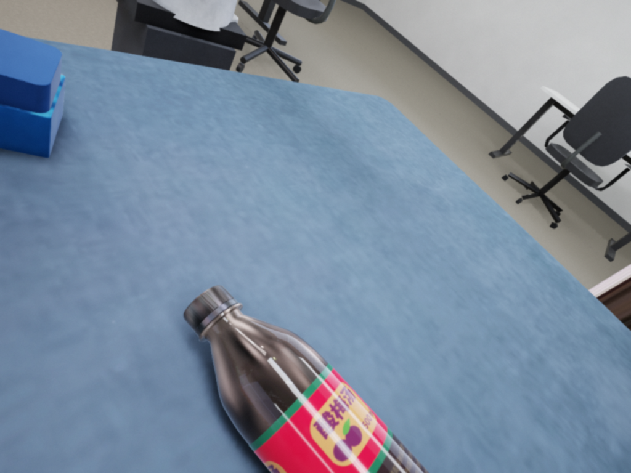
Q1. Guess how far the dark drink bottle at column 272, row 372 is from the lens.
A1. About 19.6 cm from the camera.

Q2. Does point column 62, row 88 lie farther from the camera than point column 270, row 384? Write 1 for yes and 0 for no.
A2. 1

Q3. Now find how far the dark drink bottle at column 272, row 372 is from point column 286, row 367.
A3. ~0.8 cm

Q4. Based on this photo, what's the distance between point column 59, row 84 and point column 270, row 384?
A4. My estimate is 28.5 cm.

